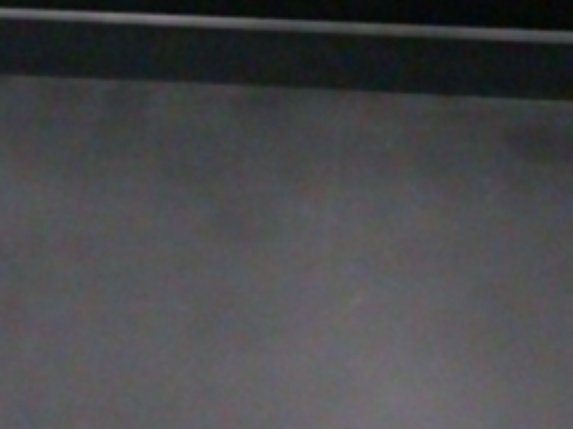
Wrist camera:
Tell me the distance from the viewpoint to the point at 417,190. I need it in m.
around 0.646 m
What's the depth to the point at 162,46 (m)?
around 0.727 m
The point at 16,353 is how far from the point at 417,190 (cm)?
around 39.0 cm
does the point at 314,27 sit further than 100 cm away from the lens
no
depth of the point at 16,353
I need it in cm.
around 48.6 cm
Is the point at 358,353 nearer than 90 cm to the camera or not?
yes
